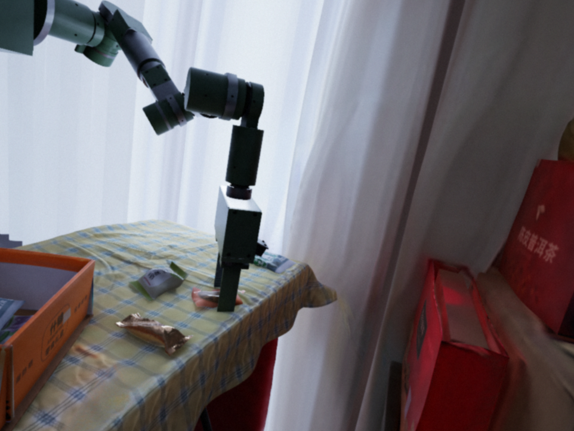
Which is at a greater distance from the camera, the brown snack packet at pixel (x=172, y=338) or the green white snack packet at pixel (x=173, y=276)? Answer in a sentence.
The green white snack packet, it's more distant.
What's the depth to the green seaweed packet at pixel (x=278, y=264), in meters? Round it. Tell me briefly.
0.70 m, roughly.
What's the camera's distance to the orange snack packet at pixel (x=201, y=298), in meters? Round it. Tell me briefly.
0.52 m or so.
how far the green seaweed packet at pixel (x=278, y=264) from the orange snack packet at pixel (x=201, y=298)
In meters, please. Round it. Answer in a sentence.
It comes to 0.22 m.
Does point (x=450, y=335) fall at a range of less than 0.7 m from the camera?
yes
